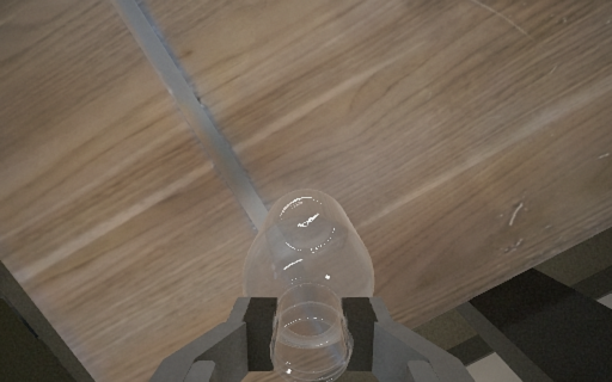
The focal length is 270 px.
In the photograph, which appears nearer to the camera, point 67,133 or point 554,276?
point 67,133

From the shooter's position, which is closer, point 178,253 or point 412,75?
point 412,75

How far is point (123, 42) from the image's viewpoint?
8.38 inches

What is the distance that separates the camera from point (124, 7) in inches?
8.22

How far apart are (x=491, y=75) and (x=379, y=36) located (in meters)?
0.095

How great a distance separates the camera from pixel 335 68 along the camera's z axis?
0.216 m

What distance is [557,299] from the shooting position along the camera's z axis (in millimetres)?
455

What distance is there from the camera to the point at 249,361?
3.46 inches

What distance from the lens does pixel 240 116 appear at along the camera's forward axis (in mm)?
221

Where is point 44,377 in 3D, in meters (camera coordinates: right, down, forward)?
(-1.089, 0.780, 1.139)

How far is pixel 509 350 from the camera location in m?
0.469

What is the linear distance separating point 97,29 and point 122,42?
2.1 centimetres

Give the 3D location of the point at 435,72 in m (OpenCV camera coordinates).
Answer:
(0.103, -0.094, 0.216)

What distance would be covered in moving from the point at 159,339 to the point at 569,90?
40.9 centimetres

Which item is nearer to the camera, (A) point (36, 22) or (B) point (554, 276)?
(A) point (36, 22)

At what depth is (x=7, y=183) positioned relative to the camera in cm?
22.9

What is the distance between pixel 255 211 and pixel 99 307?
0.550 ft
